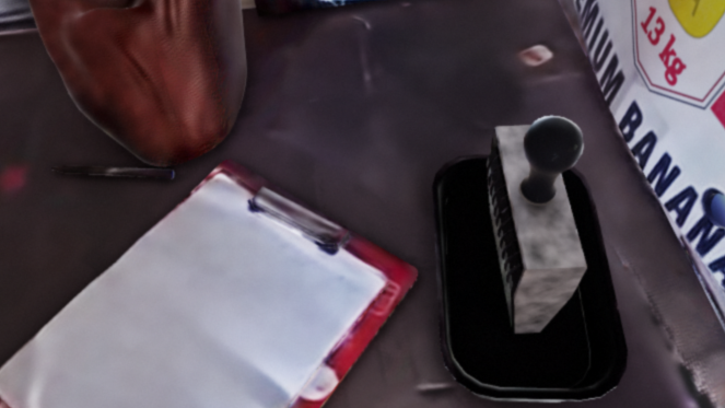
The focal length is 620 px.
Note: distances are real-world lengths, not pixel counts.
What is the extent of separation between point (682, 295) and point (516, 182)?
0.671ft

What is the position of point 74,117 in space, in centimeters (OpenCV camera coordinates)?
(-29.8, -9.0, 64.6)

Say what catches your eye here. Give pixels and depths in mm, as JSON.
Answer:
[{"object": "stamp", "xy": [539, 267], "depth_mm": 380}, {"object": "pen", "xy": [121, 171], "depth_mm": 593}]

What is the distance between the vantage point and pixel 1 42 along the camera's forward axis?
719mm

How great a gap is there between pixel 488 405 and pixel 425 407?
47 mm

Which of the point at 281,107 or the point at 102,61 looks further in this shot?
the point at 281,107

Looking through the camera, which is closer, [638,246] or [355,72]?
[638,246]

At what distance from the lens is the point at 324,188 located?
58.2 cm

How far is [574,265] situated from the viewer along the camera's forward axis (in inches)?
14.94

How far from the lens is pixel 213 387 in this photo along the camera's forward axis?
46.4cm

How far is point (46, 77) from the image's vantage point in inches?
26.89

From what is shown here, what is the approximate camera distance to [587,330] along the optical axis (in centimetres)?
48.1

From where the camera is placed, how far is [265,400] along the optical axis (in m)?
0.458

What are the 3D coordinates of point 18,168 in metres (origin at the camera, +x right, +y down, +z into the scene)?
(-0.336, -0.034, 0.609)

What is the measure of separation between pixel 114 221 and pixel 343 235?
8.48 inches

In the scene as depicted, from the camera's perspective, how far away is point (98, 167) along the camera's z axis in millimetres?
595

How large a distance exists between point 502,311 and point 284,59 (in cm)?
37.5
